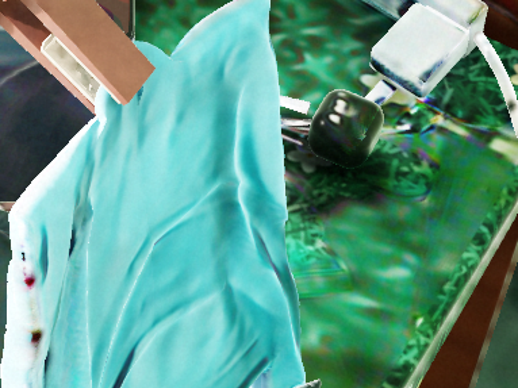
A grasp on the white charger plug requires a jaw opening of about 5 cm.
To grasp the small black cube, the gripper must open about 4 cm.
